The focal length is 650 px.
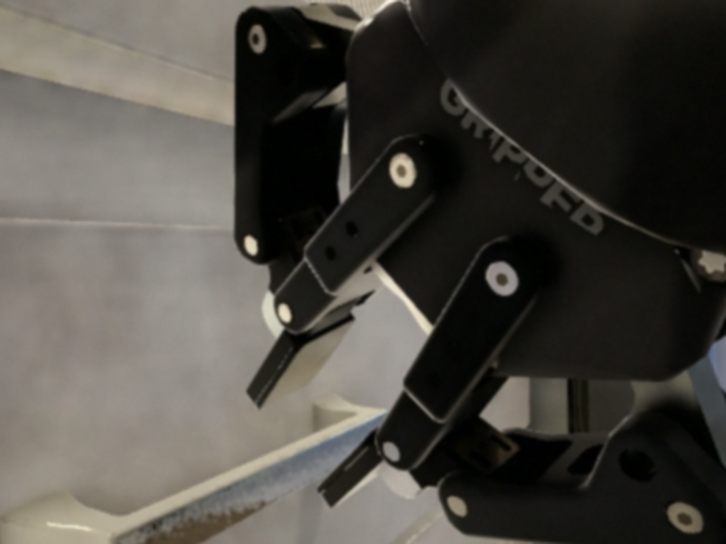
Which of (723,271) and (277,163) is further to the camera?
(277,163)

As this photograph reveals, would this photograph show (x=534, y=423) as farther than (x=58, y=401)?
Yes

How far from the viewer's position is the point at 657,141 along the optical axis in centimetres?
7.3

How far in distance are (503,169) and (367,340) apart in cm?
20.2

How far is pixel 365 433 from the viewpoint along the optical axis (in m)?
0.241

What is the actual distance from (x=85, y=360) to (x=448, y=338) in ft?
0.335

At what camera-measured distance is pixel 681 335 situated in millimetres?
100

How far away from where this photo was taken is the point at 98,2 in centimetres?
16.3

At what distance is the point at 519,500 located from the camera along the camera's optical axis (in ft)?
0.413

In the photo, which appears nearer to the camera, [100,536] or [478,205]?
[478,205]

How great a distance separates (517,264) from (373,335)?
0.208 metres

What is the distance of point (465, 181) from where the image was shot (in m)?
0.116

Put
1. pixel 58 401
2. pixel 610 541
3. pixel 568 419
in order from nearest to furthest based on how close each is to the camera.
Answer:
pixel 610 541 < pixel 58 401 < pixel 568 419

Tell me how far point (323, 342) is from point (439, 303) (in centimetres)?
5.5

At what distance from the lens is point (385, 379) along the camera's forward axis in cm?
32.2

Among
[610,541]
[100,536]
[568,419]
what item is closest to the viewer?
[610,541]

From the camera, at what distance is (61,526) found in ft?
0.478

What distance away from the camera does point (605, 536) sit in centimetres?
11.5

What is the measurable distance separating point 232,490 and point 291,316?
0.179 ft

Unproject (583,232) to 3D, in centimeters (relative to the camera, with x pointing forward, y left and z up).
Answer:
(10.4, -3.4, 0.6)

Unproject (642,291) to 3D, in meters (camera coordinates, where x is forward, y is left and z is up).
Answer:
(0.101, -0.042, -0.003)

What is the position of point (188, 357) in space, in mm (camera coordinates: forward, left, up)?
(203, 55, -27)

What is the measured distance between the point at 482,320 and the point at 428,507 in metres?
0.281
